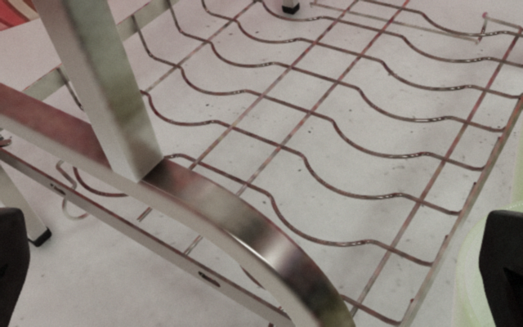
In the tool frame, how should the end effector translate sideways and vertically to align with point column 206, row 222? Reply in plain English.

Move 1.4cm left and 1.4cm down.

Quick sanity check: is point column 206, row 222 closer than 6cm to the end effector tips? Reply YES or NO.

YES

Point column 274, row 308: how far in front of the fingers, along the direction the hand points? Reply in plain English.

6.2cm ahead.

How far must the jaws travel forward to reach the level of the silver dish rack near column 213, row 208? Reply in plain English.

Approximately 3.3cm.

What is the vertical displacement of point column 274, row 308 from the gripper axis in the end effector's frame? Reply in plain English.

Point column 274, row 308 is 6.6cm down.

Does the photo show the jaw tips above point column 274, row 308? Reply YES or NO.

YES.

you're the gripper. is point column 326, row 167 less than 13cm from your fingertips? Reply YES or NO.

NO

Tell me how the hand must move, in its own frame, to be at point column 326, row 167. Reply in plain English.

Go 4.5cm right, 8.4cm down and 23.2cm forward.

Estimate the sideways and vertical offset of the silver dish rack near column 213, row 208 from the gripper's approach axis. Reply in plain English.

Shift 1.2cm left and 1.0cm down.

